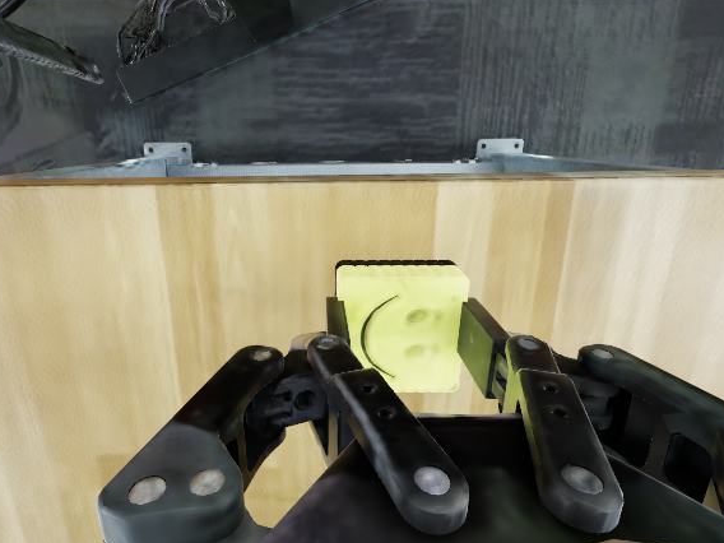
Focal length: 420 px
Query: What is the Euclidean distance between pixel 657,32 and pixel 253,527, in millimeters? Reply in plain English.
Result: Straight line: 1149 mm.
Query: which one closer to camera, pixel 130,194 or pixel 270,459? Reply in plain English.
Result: Looks like pixel 130,194.
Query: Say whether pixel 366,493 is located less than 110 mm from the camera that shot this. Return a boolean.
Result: true
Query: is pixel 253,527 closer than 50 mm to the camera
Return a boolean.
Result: false
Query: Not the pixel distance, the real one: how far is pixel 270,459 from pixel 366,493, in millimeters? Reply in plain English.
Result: roughly 190 mm
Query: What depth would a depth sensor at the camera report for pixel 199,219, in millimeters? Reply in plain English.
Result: About 199 mm.
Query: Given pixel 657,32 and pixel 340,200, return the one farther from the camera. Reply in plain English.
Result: Pixel 657,32 lies farther out.
